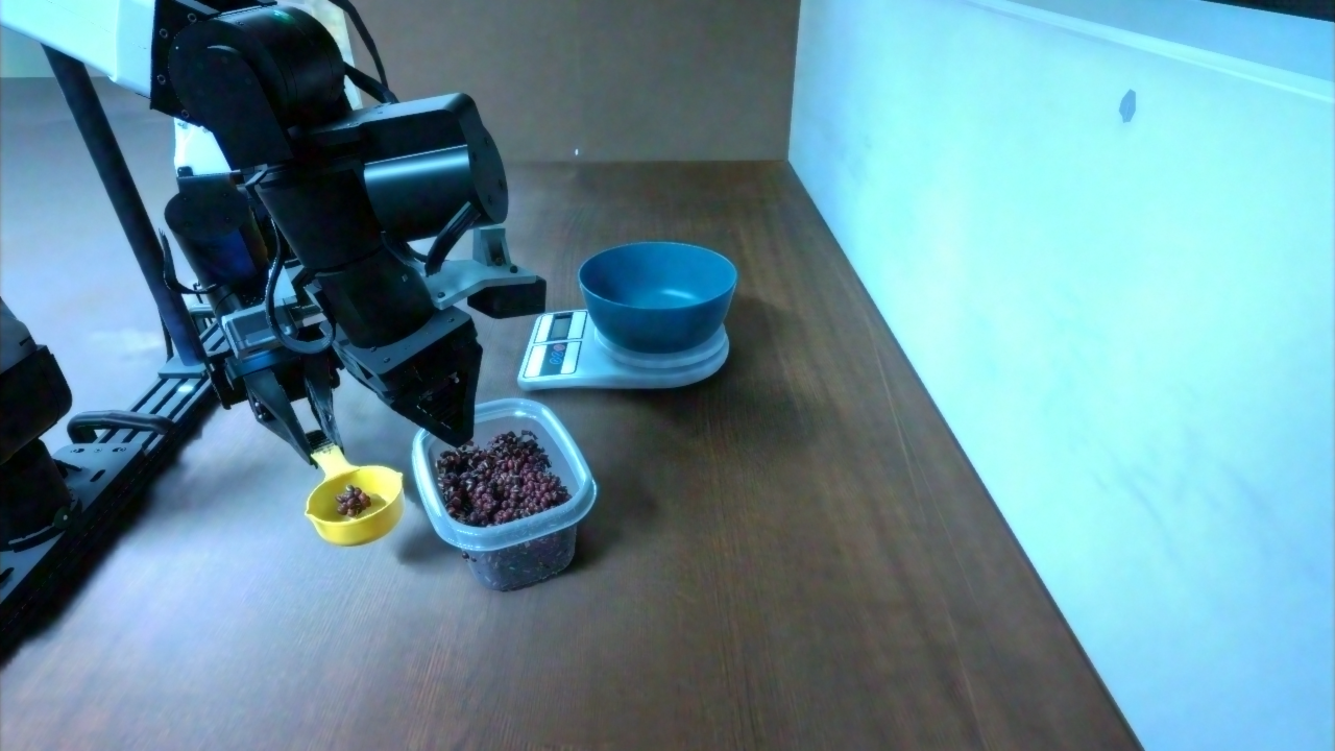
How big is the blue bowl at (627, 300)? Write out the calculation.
Actual span ≈ 14.9 cm
Opposite edges: (584, 297), (731, 297)
Apparent span = 731 − 584 = 147 px
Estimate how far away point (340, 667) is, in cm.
51.0
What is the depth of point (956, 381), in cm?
72.4
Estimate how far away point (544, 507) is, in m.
0.589
